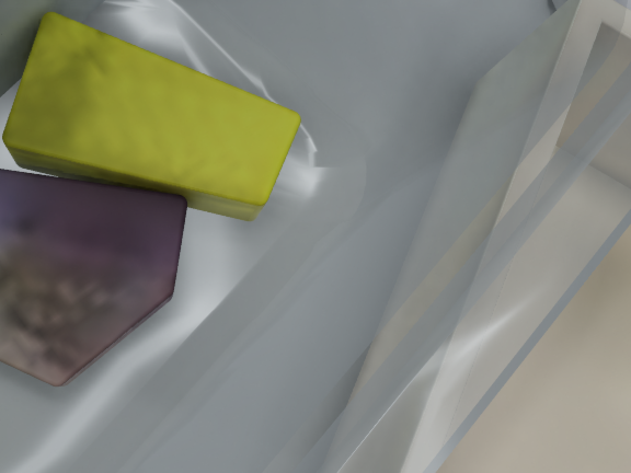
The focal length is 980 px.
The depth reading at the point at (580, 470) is 22.7 cm.
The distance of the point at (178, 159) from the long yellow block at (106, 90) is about 2.0 cm.
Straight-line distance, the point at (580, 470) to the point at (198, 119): 11.8 cm.
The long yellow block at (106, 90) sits 20.0 cm from the camera.
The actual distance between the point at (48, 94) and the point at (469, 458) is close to 12.2 cm.
